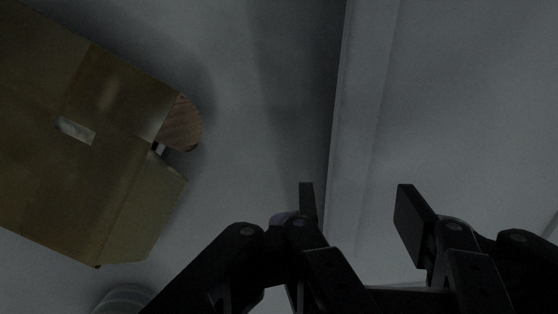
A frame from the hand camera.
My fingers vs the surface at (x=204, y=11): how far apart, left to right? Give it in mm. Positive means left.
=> +96
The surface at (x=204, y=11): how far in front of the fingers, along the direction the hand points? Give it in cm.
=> 11.6
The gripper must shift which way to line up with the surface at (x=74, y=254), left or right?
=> left
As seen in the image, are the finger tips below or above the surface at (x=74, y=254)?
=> above
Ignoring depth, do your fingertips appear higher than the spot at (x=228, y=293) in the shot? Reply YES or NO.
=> YES
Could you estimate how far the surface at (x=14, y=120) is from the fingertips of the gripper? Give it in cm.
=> 20.6
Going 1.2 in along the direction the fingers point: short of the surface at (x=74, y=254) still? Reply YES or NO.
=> YES
